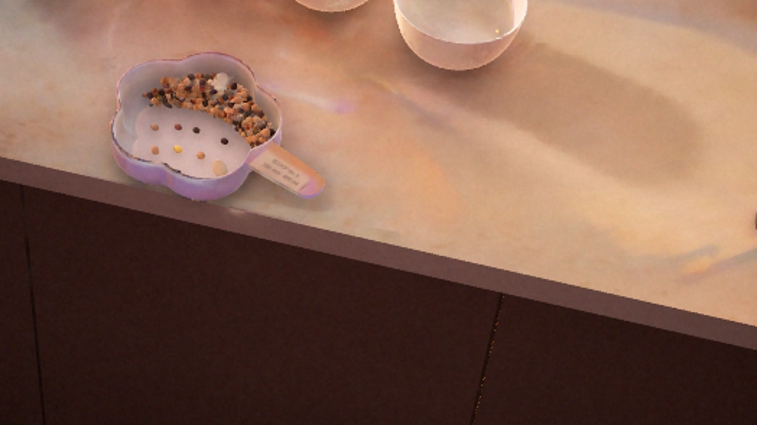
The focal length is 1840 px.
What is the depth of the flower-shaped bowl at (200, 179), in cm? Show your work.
Physical size ≈ 14.7 cm
Edge pixels: (110, 128), (283, 123)
Size in the image = √((283 − 110)² + (128 − 123)²) = 173 px
Depth = focal length × physical size / size in the image = 1840 × 14.7 / 173 = 156.3 cm
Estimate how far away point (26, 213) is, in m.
1.864
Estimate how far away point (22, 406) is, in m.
2.153
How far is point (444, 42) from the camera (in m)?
1.582
